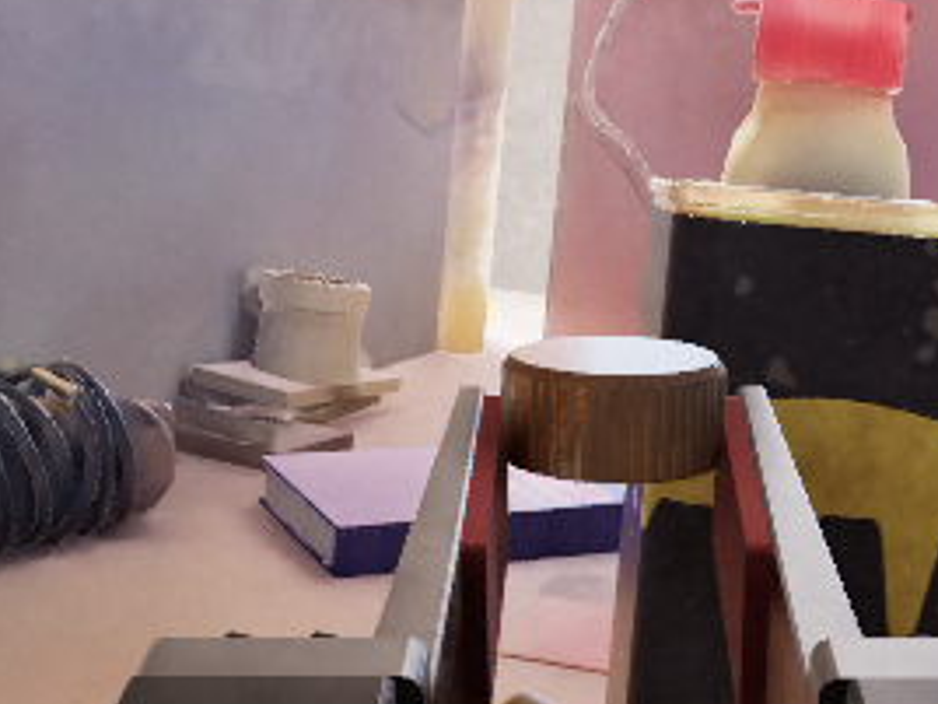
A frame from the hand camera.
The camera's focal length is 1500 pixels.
the ribbed bottle cap @ column 621, row 439 width estimate:
29 mm
camera range to the beige pipe fitting:
1070 mm
Euclidean distance the ribbed bottle cap @ column 621, row 439 to the beige pipe fitting @ column 292, row 330:
912 mm
